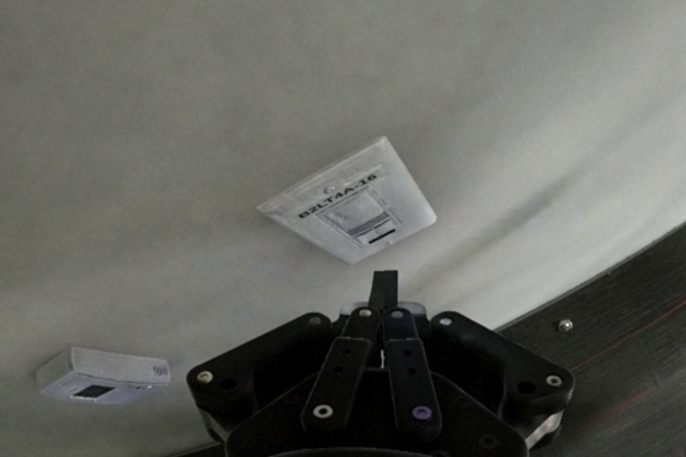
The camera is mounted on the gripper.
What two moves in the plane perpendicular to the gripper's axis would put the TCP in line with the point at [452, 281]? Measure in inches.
2.6 right and 5.0 down
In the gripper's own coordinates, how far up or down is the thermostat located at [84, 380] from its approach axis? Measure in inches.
4.1 down
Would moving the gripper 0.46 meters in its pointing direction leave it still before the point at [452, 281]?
no
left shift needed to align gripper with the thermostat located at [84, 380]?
yes
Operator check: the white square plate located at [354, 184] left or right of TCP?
left
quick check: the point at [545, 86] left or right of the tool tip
right
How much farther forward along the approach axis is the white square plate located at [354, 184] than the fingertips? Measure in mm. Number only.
28
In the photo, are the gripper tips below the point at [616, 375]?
no
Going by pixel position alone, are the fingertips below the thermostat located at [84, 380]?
no
